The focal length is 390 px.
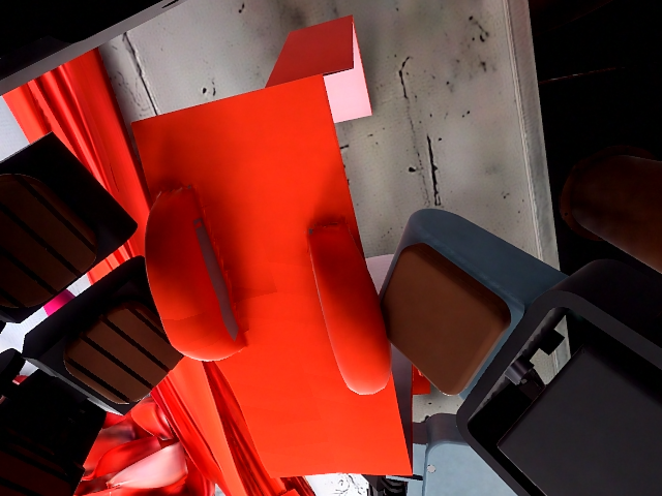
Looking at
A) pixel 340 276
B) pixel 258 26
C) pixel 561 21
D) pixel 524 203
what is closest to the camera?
pixel 340 276

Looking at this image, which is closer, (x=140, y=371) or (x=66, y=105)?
(x=140, y=371)

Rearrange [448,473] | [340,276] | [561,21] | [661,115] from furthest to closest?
[561,21], [661,115], [448,473], [340,276]

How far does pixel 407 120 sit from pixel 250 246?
24.4cm

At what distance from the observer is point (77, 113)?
0.975ft

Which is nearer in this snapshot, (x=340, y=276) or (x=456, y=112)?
(x=340, y=276)

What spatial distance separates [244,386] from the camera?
88 millimetres

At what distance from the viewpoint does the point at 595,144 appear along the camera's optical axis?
2.472ft

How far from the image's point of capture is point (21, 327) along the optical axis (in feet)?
1.313

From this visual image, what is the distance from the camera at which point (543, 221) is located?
312 mm

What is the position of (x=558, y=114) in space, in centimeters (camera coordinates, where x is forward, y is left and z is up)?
(74.5, -43.4, 25.6)

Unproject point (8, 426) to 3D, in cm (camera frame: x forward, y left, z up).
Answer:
(6.3, 5.2, -2.9)

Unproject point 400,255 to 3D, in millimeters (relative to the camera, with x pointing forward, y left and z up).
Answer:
(60, -11, -1)

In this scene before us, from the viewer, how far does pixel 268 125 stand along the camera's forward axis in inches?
2.64

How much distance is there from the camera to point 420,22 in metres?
0.267

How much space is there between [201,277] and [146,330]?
1.6 centimetres

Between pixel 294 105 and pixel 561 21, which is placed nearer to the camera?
pixel 294 105

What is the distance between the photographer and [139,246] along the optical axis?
32.2 cm

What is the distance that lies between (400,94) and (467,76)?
0.047m

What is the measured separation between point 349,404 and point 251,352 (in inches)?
0.95

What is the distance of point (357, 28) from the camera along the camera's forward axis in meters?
0.273

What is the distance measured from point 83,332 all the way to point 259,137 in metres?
0.044

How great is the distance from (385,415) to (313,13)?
0.276 metres
